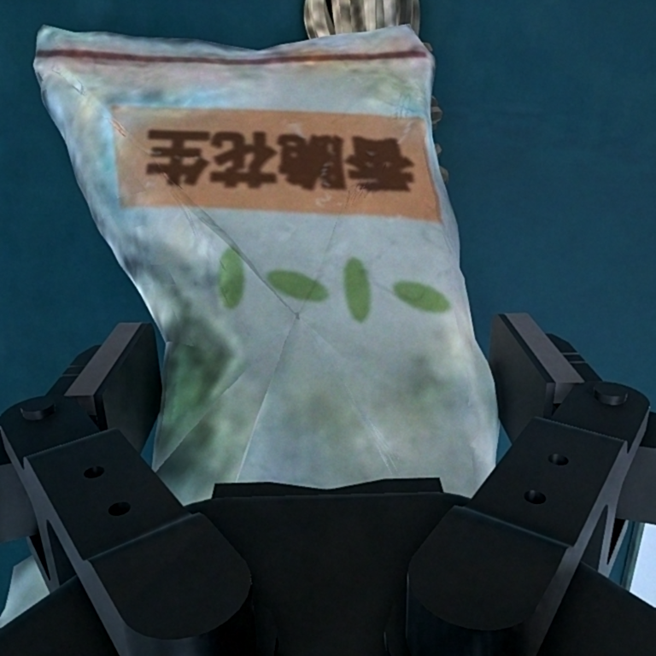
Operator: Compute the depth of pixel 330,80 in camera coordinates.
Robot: 0.193 m.
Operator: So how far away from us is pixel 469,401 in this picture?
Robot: 0.137 m.
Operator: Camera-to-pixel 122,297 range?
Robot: 0.293 m.
